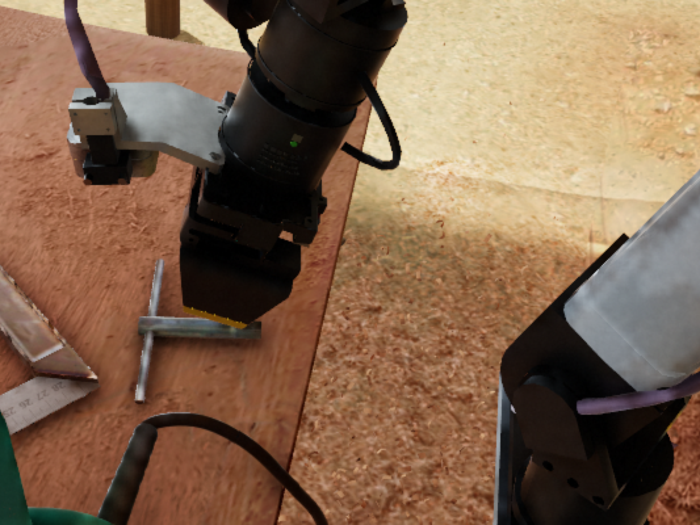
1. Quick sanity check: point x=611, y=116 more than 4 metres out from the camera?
no
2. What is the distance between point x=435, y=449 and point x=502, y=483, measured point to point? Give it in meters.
0.91 metres
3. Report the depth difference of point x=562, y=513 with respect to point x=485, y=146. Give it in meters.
-1.52 metres
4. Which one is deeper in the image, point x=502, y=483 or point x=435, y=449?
point x=435, y=449
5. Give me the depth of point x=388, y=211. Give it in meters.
1.82 metres
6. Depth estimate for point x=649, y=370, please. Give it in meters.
0.39 metres
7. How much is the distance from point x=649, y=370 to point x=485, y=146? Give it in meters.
1.63 metres
